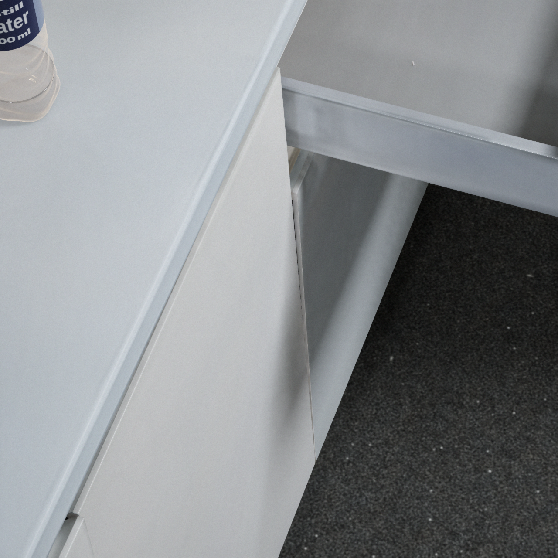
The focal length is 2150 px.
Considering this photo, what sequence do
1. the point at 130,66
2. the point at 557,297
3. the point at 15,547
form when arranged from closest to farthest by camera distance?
the point at 15,547 → the point at 130,66 → the point at 557,297

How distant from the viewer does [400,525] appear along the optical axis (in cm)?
250.5

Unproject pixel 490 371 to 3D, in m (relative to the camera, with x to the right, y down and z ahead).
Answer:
(0.257, 0.113, 2.613)

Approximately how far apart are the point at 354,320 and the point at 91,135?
742 millimetres

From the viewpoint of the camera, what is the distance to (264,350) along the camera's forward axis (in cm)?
203.0

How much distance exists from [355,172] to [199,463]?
1.398ft

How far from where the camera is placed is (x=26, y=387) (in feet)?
5.20

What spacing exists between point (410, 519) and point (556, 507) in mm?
171

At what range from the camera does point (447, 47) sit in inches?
78.57

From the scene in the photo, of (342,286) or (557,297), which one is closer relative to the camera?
(342,286)

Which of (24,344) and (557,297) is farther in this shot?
(557,297)

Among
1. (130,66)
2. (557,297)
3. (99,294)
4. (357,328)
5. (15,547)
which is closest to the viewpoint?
(15,547)

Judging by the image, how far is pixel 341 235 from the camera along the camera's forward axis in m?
2.21

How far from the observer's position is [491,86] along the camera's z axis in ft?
6.46

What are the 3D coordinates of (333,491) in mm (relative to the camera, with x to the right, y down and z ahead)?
(64, 250, 2535)

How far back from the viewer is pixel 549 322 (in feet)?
8.68

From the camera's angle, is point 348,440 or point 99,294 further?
point 348,440

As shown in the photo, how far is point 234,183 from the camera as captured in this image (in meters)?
1.77

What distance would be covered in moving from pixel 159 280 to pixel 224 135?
0.467ft

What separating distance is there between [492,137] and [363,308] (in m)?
0.60

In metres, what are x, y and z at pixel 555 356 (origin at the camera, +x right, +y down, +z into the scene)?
(0.336, 0.094, 2.620)

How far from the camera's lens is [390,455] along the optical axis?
2.56 m
